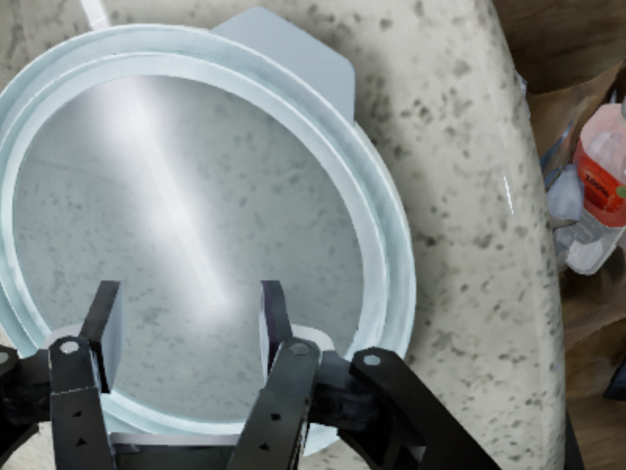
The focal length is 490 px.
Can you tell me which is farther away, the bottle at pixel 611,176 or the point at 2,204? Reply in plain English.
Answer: Probably the bottle at pixel 611,176.
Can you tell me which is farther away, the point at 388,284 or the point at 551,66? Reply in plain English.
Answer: Probably the point at 551,66.
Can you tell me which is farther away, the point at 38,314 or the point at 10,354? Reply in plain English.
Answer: Probably the point at 38,314.
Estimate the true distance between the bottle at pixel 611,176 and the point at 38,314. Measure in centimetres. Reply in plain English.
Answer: About 48.7cm, straight-line.
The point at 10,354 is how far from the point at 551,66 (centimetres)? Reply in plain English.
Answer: Somewhere around 102.0cm.
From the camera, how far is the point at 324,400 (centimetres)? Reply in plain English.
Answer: Around 13.1cm.
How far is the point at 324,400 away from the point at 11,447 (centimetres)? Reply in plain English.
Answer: Approximately 8.8cm.
